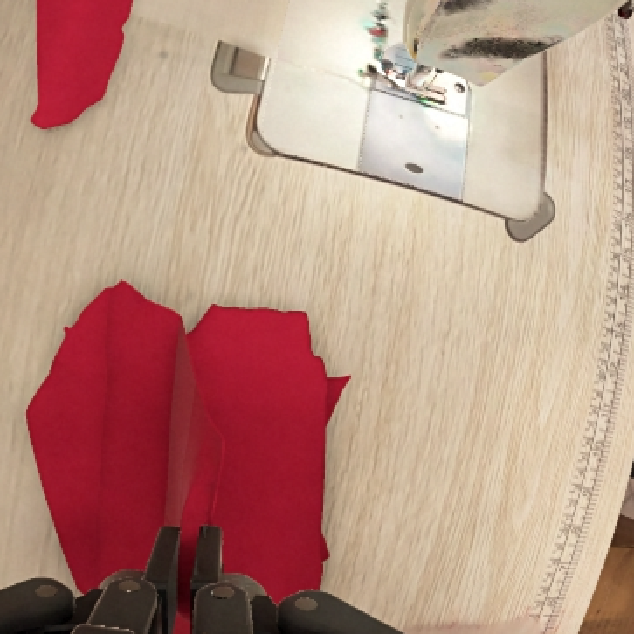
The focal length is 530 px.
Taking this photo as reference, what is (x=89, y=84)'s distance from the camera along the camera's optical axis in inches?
10.31

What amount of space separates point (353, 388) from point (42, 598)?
0.205 meters

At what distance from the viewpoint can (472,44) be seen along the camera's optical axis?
20.8 cm

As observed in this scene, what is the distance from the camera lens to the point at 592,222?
31.2cm

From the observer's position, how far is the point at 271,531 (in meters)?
0.259

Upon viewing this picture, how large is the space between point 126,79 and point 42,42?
6.3 cm

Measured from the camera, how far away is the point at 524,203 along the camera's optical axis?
0.303 meters

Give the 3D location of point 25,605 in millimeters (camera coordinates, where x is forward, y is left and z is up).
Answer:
(85, 59, -60)

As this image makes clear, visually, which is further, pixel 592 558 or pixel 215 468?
pixel 592 558

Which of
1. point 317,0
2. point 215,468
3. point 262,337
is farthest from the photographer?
point 317,0

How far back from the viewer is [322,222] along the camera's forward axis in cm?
28.1

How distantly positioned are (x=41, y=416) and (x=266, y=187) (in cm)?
17.3

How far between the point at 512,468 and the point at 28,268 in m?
0.299

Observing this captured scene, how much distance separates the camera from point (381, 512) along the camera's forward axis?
276mm

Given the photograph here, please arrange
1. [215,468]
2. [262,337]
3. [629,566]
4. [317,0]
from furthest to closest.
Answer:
[629,566] > [317,0] > [262,337] > [215,468]

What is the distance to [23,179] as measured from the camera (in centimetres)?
25.4

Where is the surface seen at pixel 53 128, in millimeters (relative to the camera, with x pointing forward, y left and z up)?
(259, 145, 111)

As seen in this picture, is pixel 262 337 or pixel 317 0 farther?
pixel 317 0

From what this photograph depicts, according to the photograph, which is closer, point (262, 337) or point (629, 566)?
point (262, 337)

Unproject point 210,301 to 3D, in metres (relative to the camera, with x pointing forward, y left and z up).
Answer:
(0.268, 0.055, 0.008)

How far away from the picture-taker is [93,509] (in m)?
0.245

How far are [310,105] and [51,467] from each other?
0.807ft

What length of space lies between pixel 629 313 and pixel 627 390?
5.0cm
